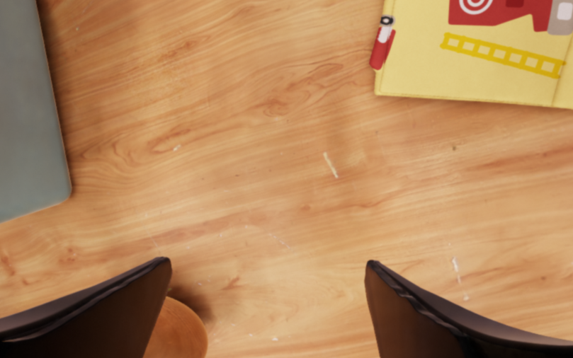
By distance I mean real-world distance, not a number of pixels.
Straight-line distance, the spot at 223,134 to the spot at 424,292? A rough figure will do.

About 26 cm

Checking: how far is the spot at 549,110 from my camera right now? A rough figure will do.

About 25 cm

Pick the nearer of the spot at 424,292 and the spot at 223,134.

The spot at 424,292

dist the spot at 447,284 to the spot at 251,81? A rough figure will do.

About 26 cm

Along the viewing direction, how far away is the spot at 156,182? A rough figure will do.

About 34 cm

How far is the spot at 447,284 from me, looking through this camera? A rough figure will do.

About 29 cm

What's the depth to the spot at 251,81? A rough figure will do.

About 31 cm

